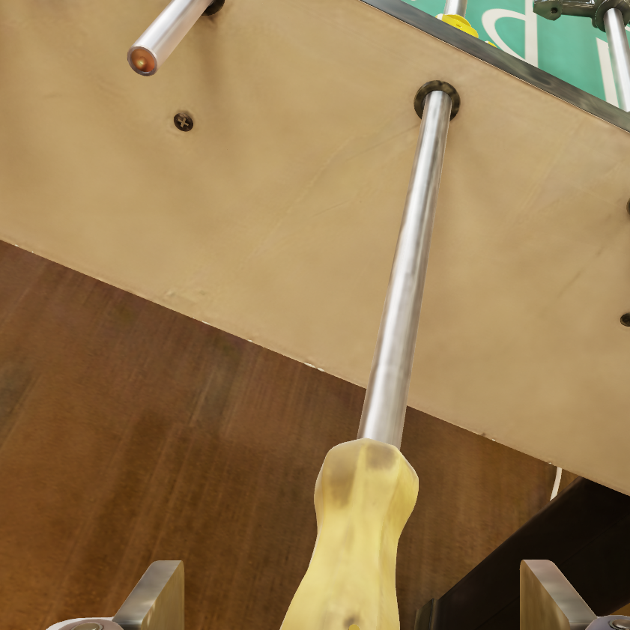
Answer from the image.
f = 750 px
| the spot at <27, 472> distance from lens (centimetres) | 107.7 |
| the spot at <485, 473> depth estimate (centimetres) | 137.6 |
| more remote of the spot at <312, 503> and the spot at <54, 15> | spot at <312, 503> |
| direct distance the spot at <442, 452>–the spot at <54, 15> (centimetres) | 108.2 |
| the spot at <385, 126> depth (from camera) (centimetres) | 46.8 |
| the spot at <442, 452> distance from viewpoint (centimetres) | 137.4 |
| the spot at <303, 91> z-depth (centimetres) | 46.3 |
